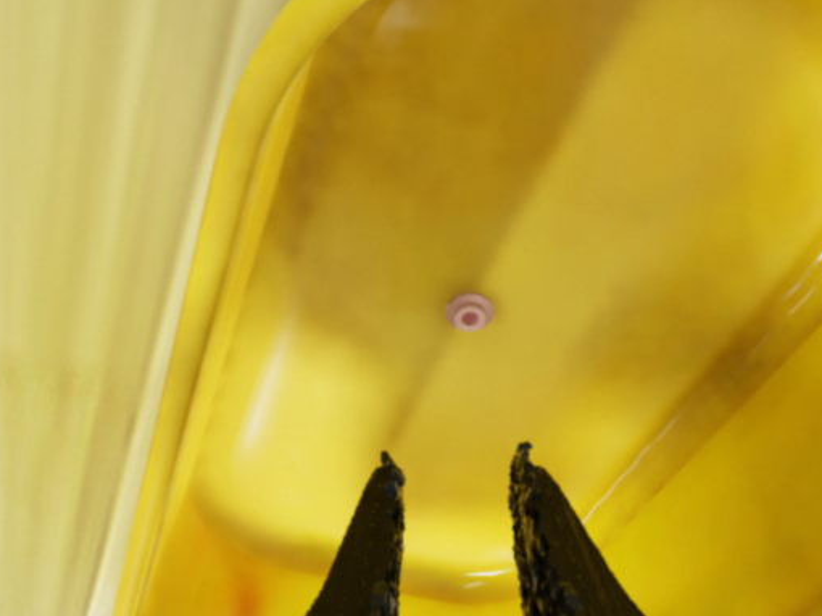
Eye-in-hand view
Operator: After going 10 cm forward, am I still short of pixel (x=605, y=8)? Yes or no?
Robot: no
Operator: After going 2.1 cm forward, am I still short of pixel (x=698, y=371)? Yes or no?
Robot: yes
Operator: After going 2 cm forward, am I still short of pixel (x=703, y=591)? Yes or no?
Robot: no
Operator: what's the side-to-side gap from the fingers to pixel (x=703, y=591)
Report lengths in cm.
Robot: right 6.2 cm
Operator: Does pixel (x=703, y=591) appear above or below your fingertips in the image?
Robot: below
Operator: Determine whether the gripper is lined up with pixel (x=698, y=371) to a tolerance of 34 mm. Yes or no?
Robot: no
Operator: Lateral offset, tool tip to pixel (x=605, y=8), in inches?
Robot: right 1.0 in
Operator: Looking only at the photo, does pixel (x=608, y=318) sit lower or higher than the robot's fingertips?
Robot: higher
